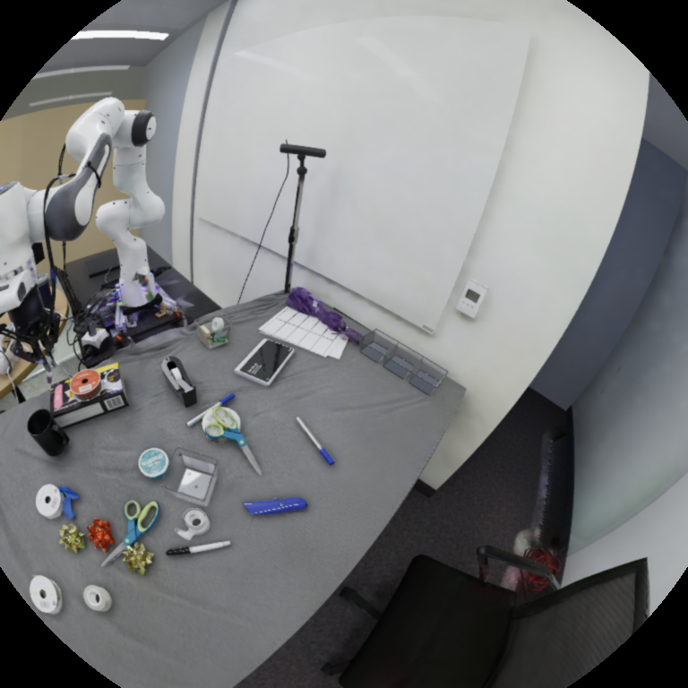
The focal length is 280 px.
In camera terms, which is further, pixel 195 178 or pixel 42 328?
pixel 195 178

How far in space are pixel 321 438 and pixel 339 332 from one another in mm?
505

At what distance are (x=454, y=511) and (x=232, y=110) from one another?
103.40 inches

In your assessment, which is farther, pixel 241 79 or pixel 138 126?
pixel 241 79

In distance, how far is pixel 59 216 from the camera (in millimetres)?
241

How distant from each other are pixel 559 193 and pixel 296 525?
1.108 metres

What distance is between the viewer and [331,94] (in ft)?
2.741

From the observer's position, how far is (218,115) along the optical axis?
1250 millimetres

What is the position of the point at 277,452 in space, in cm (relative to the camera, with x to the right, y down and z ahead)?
(-16.3, 26.6, 64.2)

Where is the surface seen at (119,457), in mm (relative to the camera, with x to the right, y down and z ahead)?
(-540, 273, 490)

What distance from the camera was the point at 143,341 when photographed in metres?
0.802

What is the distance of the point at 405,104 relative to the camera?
71.1 cm

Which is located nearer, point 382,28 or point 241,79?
point 382,28

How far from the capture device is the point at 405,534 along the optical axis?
1.149 metres

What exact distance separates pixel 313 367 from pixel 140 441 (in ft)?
1.906

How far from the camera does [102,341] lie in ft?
2.355

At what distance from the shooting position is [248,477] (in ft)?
1.870
